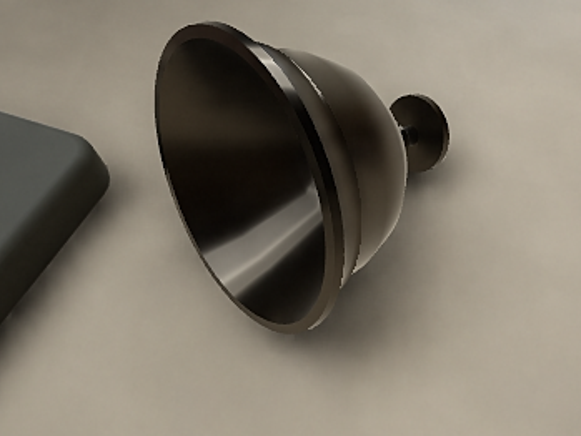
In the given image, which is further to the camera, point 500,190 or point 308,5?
point 308,5

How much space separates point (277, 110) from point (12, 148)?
0.195 ft

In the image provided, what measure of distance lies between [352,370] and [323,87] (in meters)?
0.05

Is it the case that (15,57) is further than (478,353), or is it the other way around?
(15,57)

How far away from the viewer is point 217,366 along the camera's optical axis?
0.309 ft

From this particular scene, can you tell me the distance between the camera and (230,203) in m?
0.11

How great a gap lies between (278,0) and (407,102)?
0.245 ft

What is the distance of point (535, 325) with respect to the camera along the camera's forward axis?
0.09 metres

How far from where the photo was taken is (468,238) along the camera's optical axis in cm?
10.2

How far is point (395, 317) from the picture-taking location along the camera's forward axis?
9.4 centimetres

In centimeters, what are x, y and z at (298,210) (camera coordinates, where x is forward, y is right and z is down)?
(10.6, 0.2, -0.1)

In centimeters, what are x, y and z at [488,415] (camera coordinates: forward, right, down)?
(8.1, 3.7, 3.7)

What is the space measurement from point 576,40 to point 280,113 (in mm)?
100

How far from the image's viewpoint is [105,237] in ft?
0.37

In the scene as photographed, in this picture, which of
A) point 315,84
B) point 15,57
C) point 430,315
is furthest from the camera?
point 15,57

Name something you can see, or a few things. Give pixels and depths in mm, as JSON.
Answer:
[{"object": "dark metallic cup", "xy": [270, 132], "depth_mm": 103}]

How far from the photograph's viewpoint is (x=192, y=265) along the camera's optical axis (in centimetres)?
10.7

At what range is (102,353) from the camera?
0.10 m
